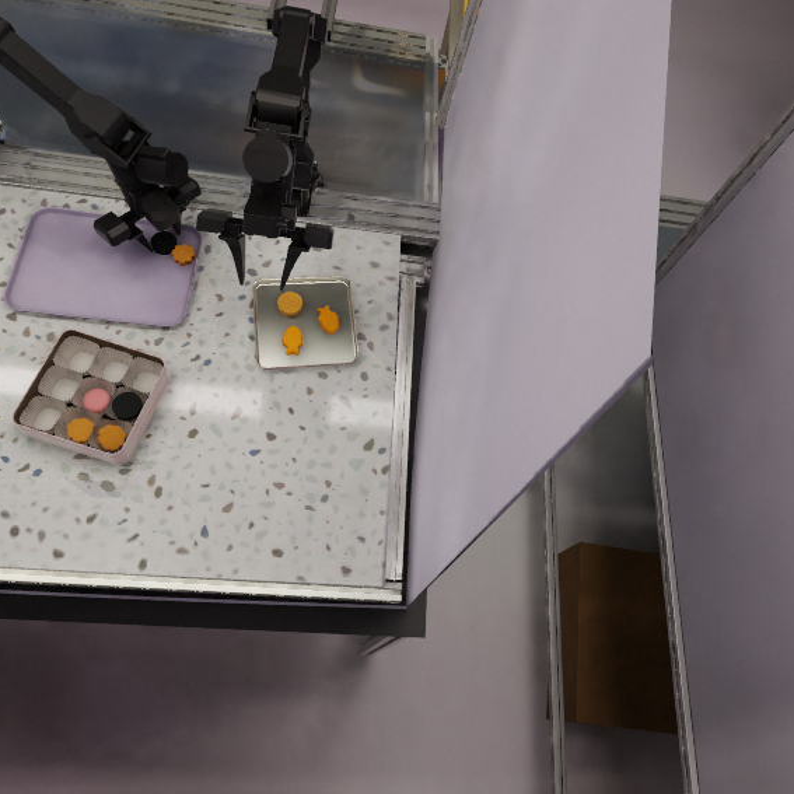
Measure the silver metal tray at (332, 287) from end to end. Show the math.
Actual span ≈ 18.2 cm
Endpoints: (255, 325), (353, 319)
Span in the image = √((353 − 255)² + (325 − 319)²) = 98 px
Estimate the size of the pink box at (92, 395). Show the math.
Actual span ≈ 19.1 cm
Endpoints: (35, 377), (151, 415)
Span in the image = √((151 − 35)² + (415 − 377)²) = 122 px
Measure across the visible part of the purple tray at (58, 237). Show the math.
Actual span ≈ 30.5 cm
Endpoints: (16, 256), (192, 279)
Span in the image = √((192 − 16)² + (279 − 256)²) = 177 px
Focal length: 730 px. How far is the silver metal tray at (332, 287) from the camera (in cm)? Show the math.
Distance from the camera = focal length × actual span ÷ span in the image = 730 × 18.2 ÷ 98 = 135.6 cm
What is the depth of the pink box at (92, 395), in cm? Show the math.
Distance from the camera = focal length × actual span ÷ span in the image = 730 × 19.1 ÷ 122 = 114.3 cm
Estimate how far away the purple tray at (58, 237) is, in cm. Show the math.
Distance from the camera = focal length × actual span ÷ span in the image = 730 × 30.5 ÷ 177 = 125.8 cm
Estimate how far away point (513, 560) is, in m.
2.175
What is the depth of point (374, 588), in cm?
119.5
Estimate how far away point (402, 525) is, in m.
1.244
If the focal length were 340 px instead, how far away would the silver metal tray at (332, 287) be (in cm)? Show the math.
Distance from the camera = focal length × actual span ÷ span in the image = 340 × 18.2 ÷ 98 = 63.1 cm
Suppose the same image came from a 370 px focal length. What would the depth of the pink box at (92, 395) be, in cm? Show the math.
Distance from the camera = focal length × actual span ÷ span in the image = 370 × 19.1 ÷ 122 = 57.9 cm
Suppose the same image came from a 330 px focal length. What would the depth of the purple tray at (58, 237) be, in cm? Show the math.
Distance from the camera = focal length × actual span ÷ span in the image = 330 × 30.5 ÷ 177 = 56.9 cm
